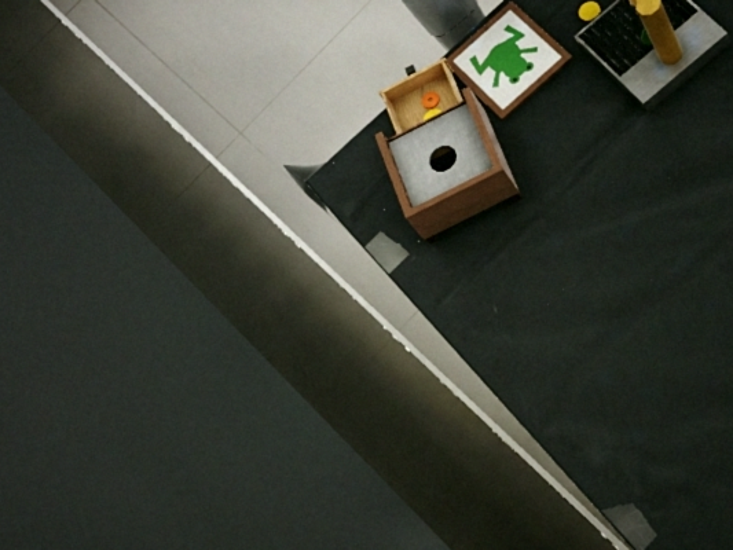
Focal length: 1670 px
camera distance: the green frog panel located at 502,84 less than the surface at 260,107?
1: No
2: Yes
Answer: 2
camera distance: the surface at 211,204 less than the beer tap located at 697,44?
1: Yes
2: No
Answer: 2
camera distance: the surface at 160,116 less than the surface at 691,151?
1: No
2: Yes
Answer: 1
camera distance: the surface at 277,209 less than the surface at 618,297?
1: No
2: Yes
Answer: 1
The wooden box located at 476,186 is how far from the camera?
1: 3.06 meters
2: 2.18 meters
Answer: 2
